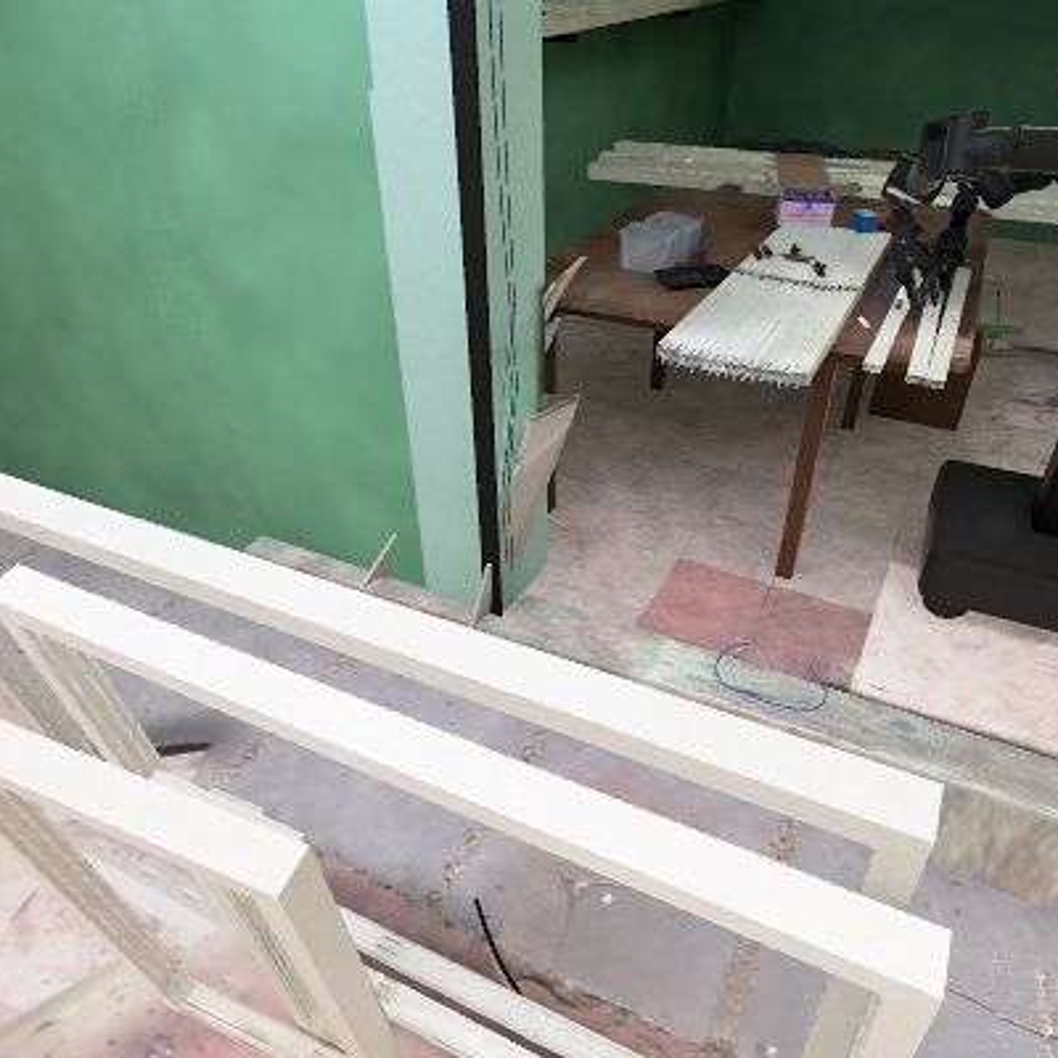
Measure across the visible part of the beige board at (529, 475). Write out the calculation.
Physical size ≈ 39.2 cm
Endpoints: (506, 538), (556, 405)
Size in the image = √((556 − 506)² + (538 − 405)²) = 142 px
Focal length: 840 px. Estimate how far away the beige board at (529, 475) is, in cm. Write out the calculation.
Distance from the camera = focal length × physical size / size in the image = 840 × 39.2 / 142 = 231.9 cm
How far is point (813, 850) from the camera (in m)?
2.148
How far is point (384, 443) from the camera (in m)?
2.275
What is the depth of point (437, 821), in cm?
222.2
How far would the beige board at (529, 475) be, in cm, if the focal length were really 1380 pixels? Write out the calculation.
Distance from the camera = focal length × physical size / size in the image = 1380 × 39.2 / 142 = 381.0 cm
